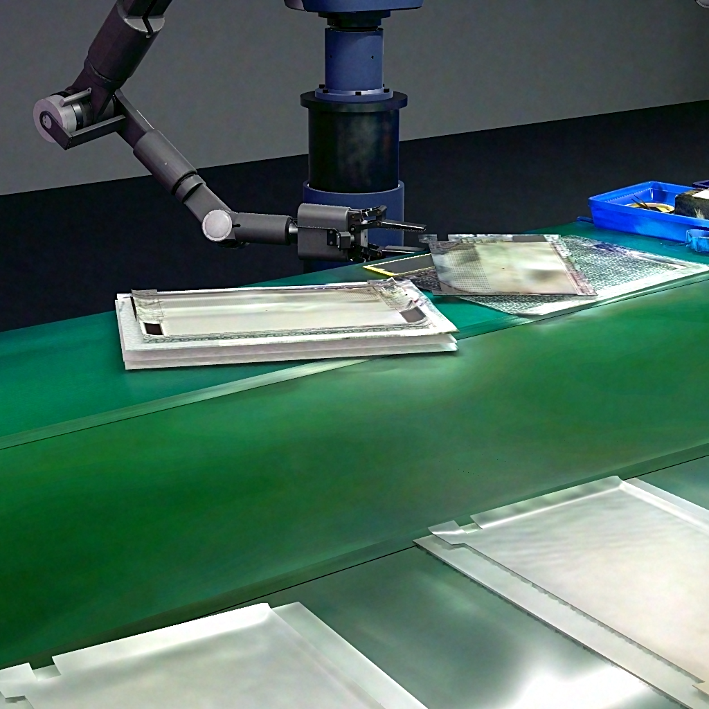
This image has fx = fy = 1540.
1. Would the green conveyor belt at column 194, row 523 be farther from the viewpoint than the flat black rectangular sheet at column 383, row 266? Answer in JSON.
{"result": false}
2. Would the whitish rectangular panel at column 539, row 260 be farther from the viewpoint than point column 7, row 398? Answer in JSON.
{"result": true}
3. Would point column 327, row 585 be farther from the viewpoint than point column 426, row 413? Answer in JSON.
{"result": false}
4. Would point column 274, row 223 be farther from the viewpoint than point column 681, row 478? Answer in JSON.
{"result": true}
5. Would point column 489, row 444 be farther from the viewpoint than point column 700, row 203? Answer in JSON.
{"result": false}
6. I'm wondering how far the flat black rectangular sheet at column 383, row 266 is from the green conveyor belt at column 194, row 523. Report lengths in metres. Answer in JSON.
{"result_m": 0.95}
